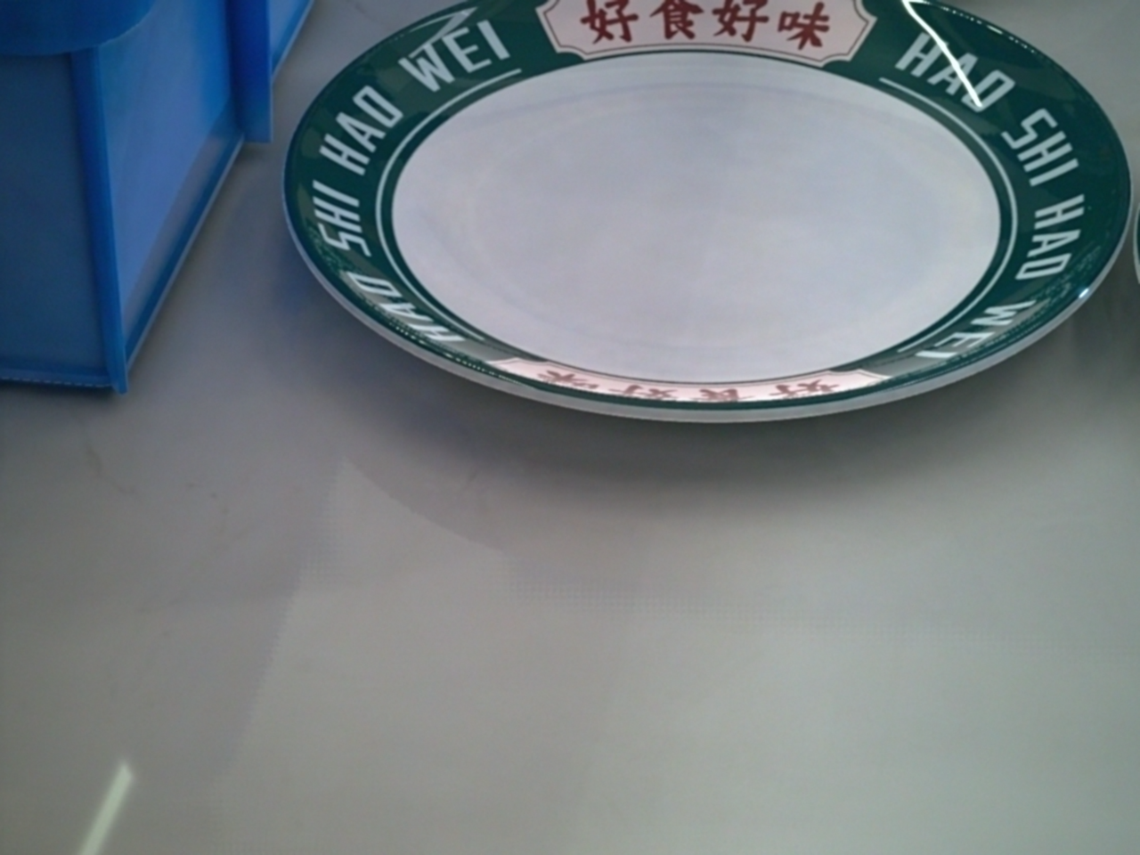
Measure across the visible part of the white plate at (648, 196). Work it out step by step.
Actual span ~ 17.7 cm
Opposite edges: (285, 211), (1131, 211)
Span in pixels = 1131 - 285 = 846 px
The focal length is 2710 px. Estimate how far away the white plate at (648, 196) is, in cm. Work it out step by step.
Depth = focal length * actual span / span in pixels = 2710 * 17.7 / 846 = 56.7 cm
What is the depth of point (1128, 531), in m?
0.513
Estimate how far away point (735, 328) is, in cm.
55.5
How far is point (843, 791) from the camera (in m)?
0.458
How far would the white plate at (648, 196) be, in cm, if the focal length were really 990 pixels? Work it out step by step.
Depth = focal length * actual span / span in pixels = 990 * 17.7 / 846 = 20.7 cm
